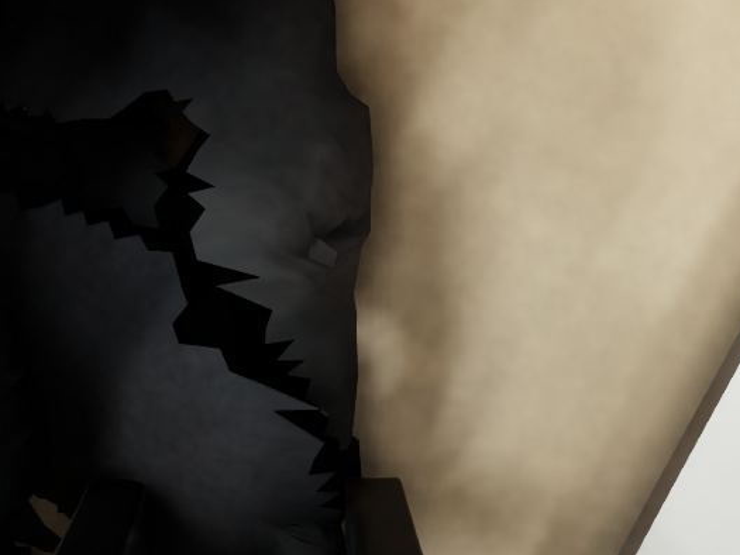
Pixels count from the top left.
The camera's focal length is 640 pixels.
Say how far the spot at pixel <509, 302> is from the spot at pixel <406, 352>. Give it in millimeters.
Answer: Roughly 16 mm.
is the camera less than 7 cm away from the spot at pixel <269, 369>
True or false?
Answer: false
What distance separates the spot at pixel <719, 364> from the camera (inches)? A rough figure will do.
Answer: 4 in from the camera.
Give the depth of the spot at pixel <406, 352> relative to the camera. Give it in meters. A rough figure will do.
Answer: That's 0.10 m.
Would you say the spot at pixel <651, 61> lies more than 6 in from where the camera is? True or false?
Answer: false
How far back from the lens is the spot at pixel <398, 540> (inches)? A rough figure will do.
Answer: Depth: 3 in.
